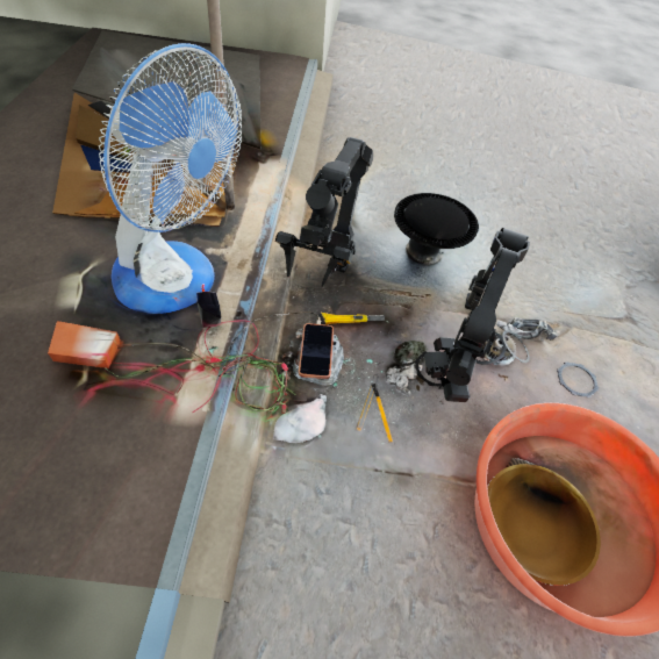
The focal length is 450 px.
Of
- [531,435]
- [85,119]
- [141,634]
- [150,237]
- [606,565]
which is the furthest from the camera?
[85,119]

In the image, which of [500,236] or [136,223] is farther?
[500,236]

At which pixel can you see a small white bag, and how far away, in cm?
(294, 422), 114.7 cm

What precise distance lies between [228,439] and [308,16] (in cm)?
208.5

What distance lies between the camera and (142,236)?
3.937 ft

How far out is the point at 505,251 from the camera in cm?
106.2

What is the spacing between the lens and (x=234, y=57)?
2.25 metres

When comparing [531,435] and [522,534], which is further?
[531,435]

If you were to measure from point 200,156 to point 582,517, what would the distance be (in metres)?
1.16

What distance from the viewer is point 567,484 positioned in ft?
3.33

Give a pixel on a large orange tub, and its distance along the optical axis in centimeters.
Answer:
(630, 557), 97.9 centimeters

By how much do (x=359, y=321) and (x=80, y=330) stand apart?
75.6cm

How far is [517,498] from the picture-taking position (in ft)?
3.40

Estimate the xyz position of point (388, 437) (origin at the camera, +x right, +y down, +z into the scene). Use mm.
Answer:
(153, 280, 1163)

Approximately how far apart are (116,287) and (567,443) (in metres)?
1.26

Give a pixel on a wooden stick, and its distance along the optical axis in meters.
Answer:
(214, 34), 1.270 meters

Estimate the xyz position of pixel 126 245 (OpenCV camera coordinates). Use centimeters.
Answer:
(-54.6, -22.3, 123.6)

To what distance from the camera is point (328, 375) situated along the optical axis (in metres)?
1.15

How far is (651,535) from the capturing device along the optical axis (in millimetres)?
1013

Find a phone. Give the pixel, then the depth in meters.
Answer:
[317,344], 1.204 meters

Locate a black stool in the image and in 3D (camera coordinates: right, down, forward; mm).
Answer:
(438,230), at (355, -320, 1485)

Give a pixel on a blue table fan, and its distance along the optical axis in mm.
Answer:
(141, 260), 1247 mm

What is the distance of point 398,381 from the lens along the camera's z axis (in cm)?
125.5
